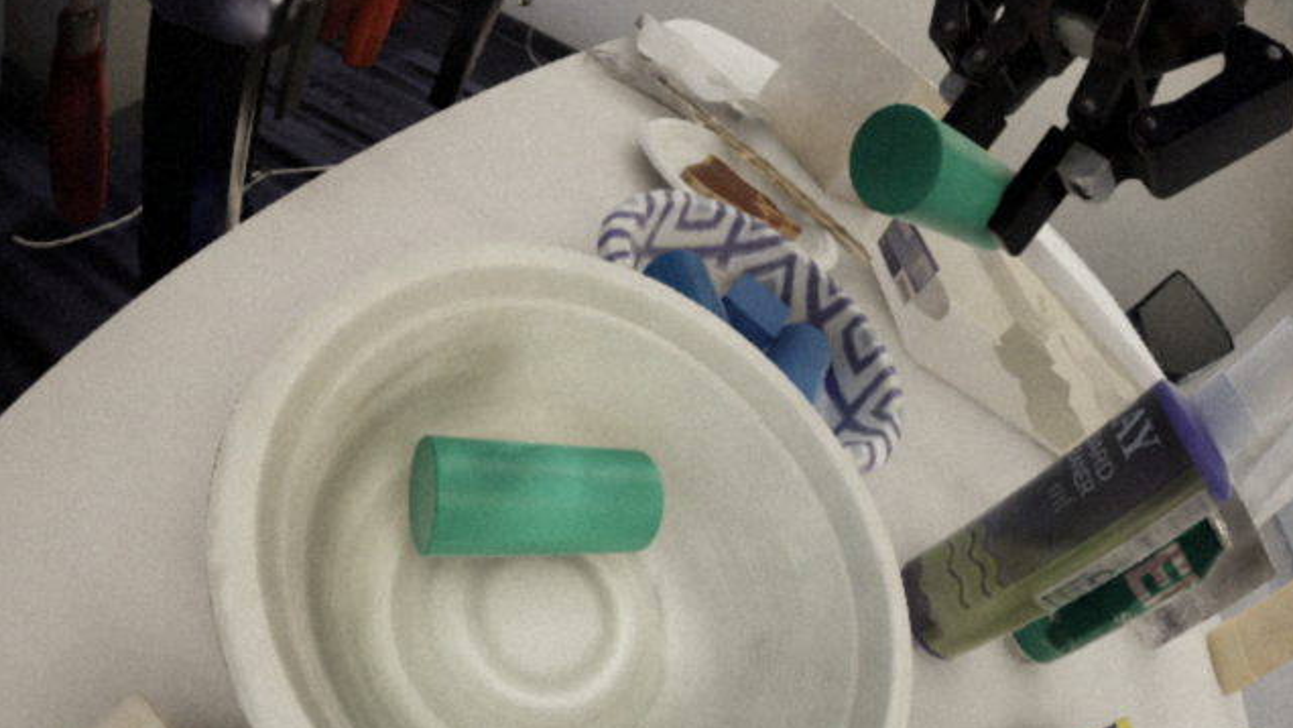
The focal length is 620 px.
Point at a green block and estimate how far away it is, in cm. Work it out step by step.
Pixel: (590, 517)
Edges: (408, 496), (662, 496)
Apparent size = 662 − 408 = 254 px
True size ≈ 6.4 cm
Depth = focal length × true size ÷ apparent size = 620 × 6.4 ÷ 254 = 15.6 cm
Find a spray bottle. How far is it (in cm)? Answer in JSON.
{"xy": [1170, 480], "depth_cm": 14.0}
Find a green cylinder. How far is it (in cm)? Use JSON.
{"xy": [928, 167], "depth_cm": 12.5}
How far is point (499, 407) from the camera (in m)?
0.169
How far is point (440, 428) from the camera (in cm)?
15.9
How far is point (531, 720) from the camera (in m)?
0.133
